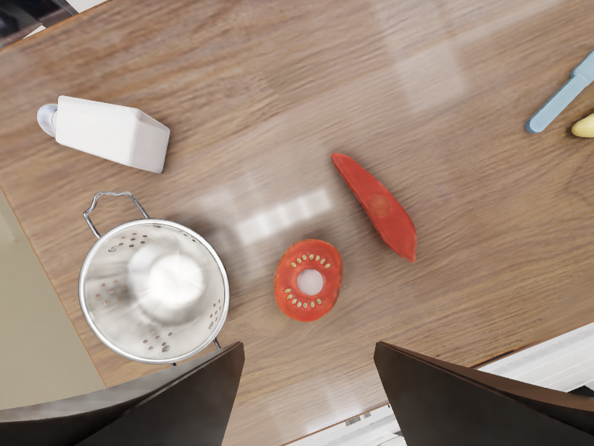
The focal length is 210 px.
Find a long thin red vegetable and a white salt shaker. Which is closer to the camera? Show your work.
Long thin red vegetable: at (402, 232), depth ≈ 15.3 cm
White salt shaker: at (124, 144), depth ≈ 13.0 cm
Comparison: 13.0 < 15.3
Closer: white salt shaker
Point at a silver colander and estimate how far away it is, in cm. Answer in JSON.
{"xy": [181, 284], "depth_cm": 16.8}
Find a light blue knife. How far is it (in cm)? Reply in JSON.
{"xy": [541, 118], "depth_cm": 16.3}
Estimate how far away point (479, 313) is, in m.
0.179
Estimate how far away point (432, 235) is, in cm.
17.3
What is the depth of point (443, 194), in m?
0.171
